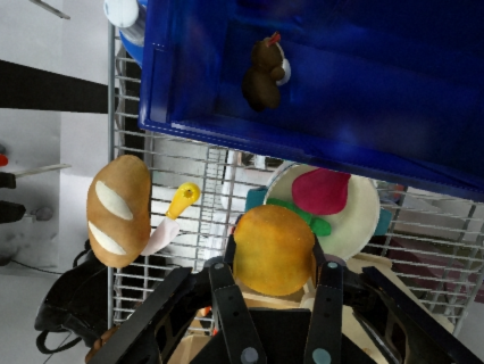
Input: Please work out how wide the yellow-orange toy fruit at (276, 233) is. Give it in mm. Just the number.
Output: 50
Input: The brown toy bread loaf at (111, 197) — how long is it? Give it in mm. Just the number.
Output: 134
Input: Between the toy knife at (167, 229) and the brown toy bread loaf at (111, 197), how far is it? Give it in mm. Just the number.
Output: 83
Input: Give me the range from the camera to the yellow-orange toy fruit at (276, 233). Give it in mm. Just the number.
Output: 145
